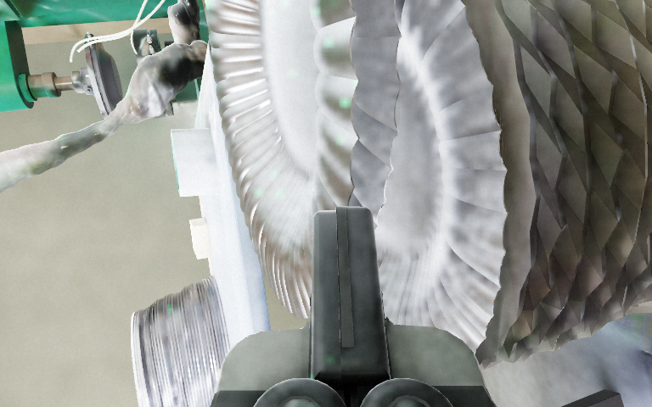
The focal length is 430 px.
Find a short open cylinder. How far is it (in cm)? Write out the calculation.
Position in the image: (199, 157)
Endpoints: (191, 128), (199, 195)
Size in the image = sqrt((199 - 191)**2 + (195 - 128)**2) = 67 px
Actual size ~ 7.7 cm
Depth = focal length * actual size / size in the image = 430 * 7.7 / 67 = 49.4 cm
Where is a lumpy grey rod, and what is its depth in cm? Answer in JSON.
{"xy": [146, 80], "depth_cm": 76.0}
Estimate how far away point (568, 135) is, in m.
0.122
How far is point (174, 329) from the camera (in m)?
0.653
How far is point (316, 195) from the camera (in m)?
0.118
